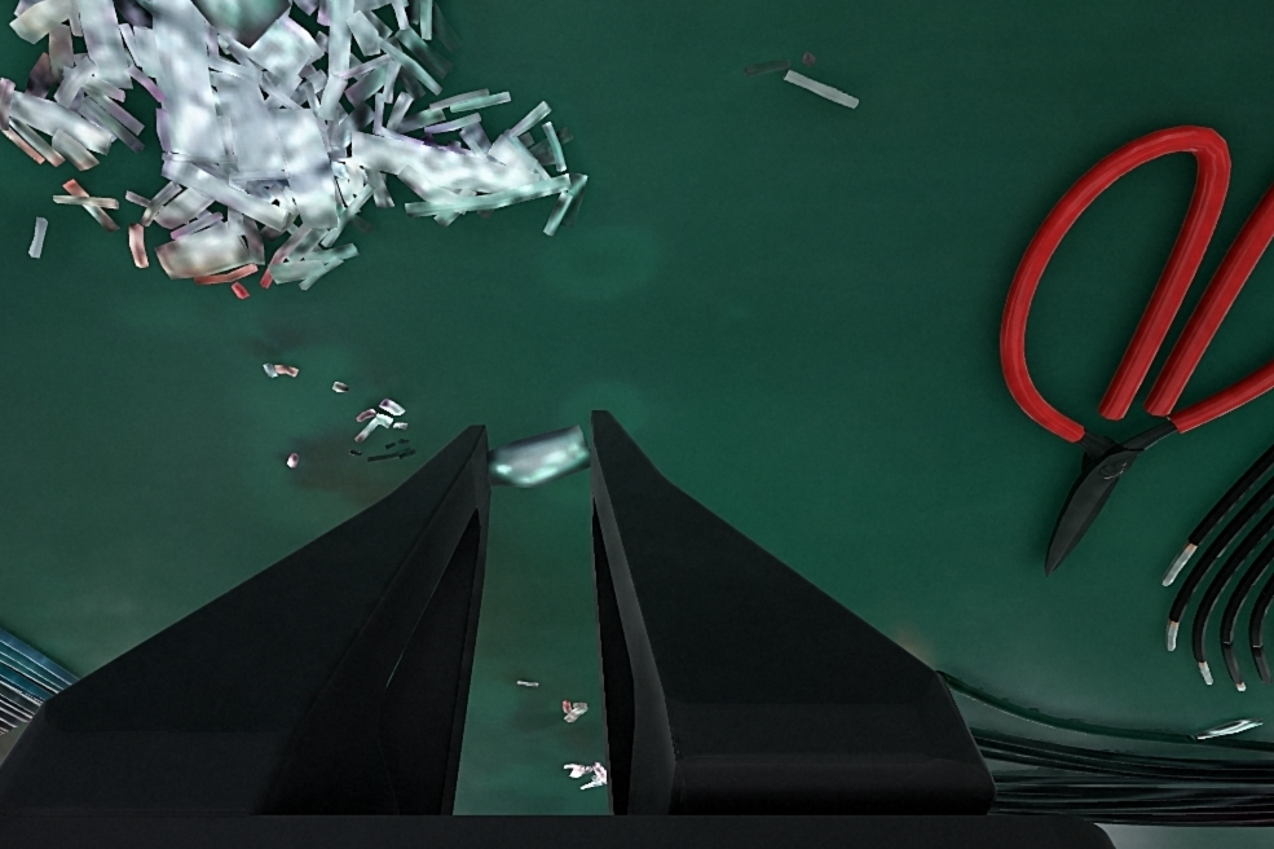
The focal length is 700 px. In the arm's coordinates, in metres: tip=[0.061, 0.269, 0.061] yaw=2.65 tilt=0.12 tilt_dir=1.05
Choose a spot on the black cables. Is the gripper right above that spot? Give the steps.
Black cables: at (1250, 544)
Going straight down, the gripper lands at: (548, 300)
Error right in the image: about 0.206 m
Error up in the image: about -0.082 m
Image right, in the arm's axes = (cos(yaw), sin(yaw)) = (cos(2.65), sin(2.65)) = (-0.882, 0.472)
Image up, in the arm's axes = (-sin(yaw), cos(yaw)) = (-0.472, -0.882)
Move = error right * image right + error up * image up = 0.206 * (-0.882, 0.472) + (-0.082) * (-0.472, -0.882) = (-0.143, 0.170) m
New position = tip + move = (0.061, 0.269) + (-0.143, 0.170) = (-0.082, 0.439) m
Length of the move = sqrt((-0.143)^2 + 0.170^2) = 0.222 m
Lined up (within 0.02 m)? 0.222 >= 0.02, so no
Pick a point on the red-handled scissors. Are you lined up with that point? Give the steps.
Red-handled scissors: at (1159, 312)
Going straight down, the gripper lands at: (548, 300)
Error right in the image: about 0.133 m
Error up in the image: about 0.002 m
Image right, in the arm's axes = (cos(yaw), sin(yaw)) = (cos(2.65), sin(2.65)) = (-0.882, 0.472)
Image up, in the arm's axes = (-sin(yaw), cos(yaw)) = (-0.472, -0.882)
Move = error right * image right + error up * image up = 0.133 * (-0.882, 0.472) + 0.002 * (-0.472, -0.882) = (-0.118, 0.061) m
New position = tip + move = (0.061, 0.269) + (-0.118, 0.061) = (-0.057, 0.330) m
Length of the move = sqrt((-0.118)^2 + 0.061^2) = 0.133 m
Lined up (within 0.02 m)? 0.133 >= 0.02, so no
